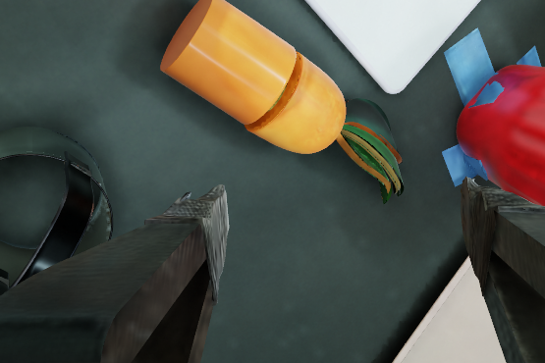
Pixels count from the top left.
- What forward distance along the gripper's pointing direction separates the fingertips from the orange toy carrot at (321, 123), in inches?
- 3 in.
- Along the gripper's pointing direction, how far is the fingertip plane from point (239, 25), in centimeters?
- 8 cm.
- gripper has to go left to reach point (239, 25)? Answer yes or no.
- Yes.
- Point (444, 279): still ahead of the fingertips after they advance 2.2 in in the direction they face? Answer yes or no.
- Yes.
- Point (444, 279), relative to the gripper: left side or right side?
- Right.
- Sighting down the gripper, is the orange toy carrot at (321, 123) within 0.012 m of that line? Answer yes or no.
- No.
